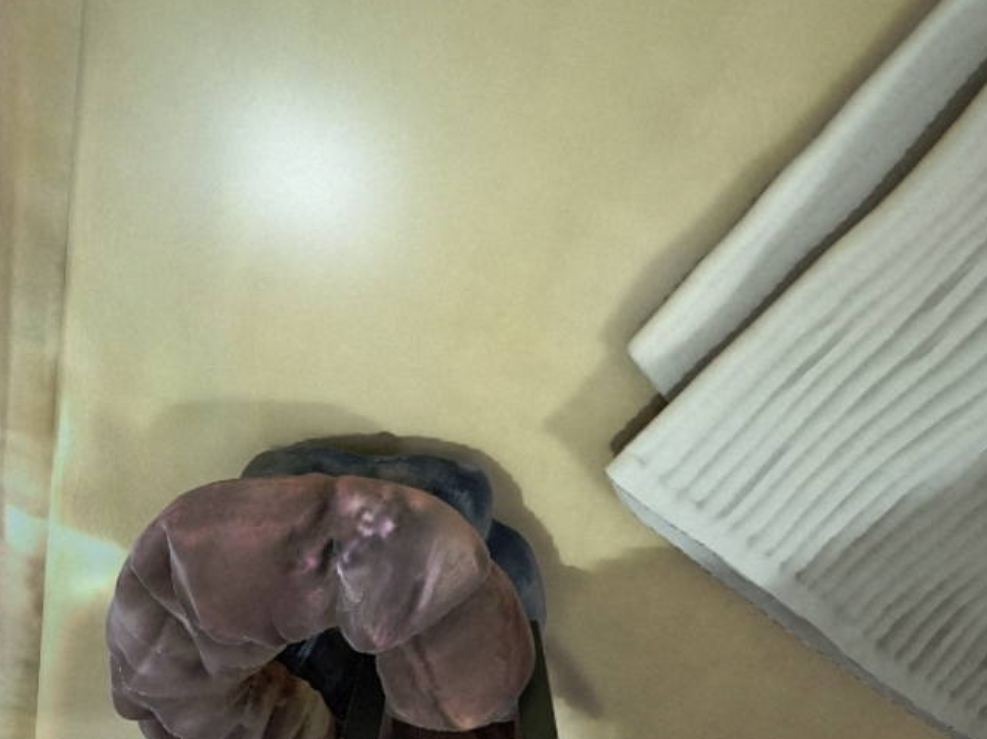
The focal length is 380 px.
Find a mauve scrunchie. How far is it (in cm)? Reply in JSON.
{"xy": [254, 575], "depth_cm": 6.9}
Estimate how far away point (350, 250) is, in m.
0.09
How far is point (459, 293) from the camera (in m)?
0.10
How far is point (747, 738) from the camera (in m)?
0.14
